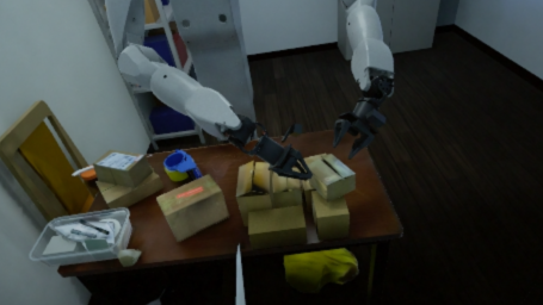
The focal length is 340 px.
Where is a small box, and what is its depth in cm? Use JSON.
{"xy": [337, 211], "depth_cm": 88.5}
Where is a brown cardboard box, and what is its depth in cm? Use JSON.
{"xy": [201, 201], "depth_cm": 96.3}
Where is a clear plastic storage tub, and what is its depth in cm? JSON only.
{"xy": [48, 231], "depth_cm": 102.2}
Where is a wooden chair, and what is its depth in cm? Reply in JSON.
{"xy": [43, 157], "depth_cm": 142.1}
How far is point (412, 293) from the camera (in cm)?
157.8
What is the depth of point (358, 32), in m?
1.035
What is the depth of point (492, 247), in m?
1.709
